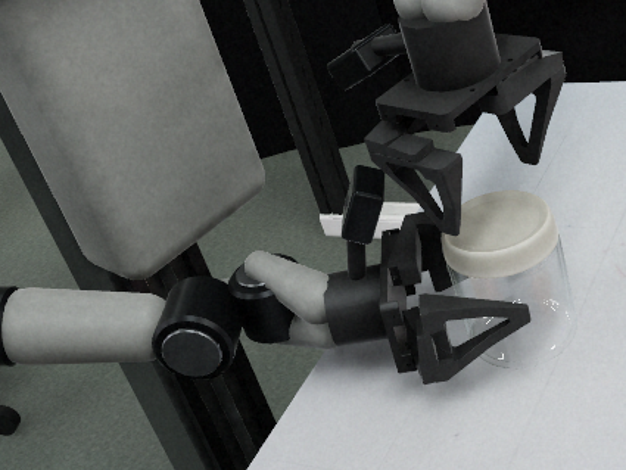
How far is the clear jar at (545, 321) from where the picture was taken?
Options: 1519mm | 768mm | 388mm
768mm

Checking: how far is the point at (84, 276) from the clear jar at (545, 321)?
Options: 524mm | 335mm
524mm

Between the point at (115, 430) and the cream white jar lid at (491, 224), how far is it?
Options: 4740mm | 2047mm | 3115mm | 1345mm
1345mm

